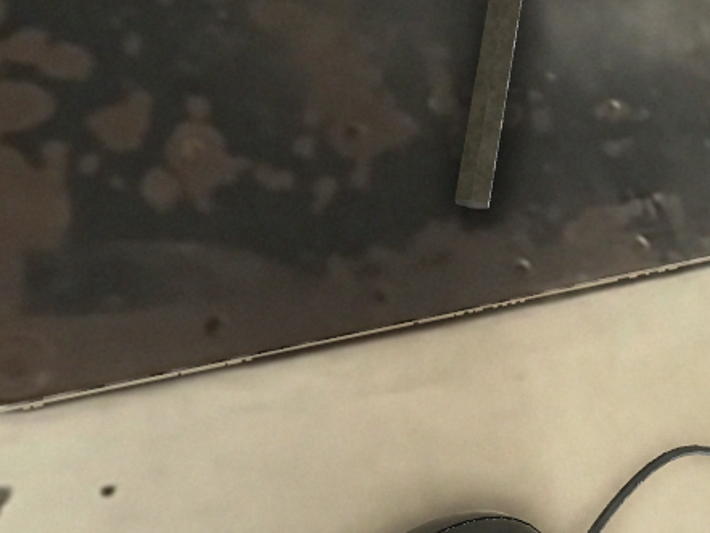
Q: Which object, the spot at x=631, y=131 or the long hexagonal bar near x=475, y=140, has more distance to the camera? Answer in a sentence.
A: Of the spot at x=631, y=131 and the long hexagonal bar near x=475, y=140, the more remote from the camera is the spot at x=631, y=131.
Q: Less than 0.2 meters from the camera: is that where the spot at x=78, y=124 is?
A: Yes
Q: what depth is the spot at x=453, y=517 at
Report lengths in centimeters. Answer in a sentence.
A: The distance from the camera to the spot at x=453, y=517 is 16.0 centimeters.
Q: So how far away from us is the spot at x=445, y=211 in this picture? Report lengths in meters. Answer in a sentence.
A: Relative to the camera, the spot at x=445, y=211 sits at a depth of 0.163 meters.
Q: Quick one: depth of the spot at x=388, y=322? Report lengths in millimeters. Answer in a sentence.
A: From the viewpoint of this photo, the spot at x=388, y=322 is 158 millimeters away.
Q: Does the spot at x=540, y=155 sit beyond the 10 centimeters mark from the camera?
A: Yes
